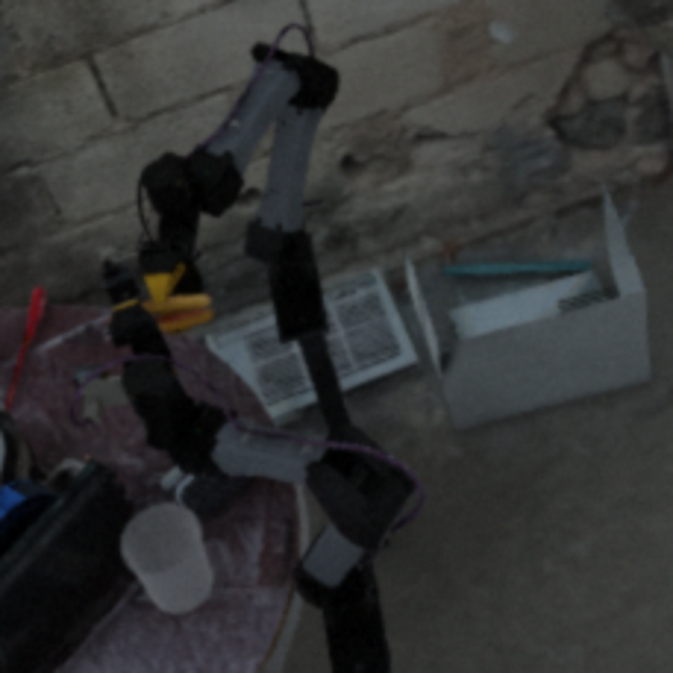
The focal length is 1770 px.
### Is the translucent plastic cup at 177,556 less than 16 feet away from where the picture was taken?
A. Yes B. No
A.

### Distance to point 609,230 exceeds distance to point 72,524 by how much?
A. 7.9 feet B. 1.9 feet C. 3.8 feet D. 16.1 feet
C.

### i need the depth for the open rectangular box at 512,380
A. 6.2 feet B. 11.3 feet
B.

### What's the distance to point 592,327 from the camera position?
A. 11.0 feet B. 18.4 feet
A.

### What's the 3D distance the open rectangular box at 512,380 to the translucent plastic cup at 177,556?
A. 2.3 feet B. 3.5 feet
B.

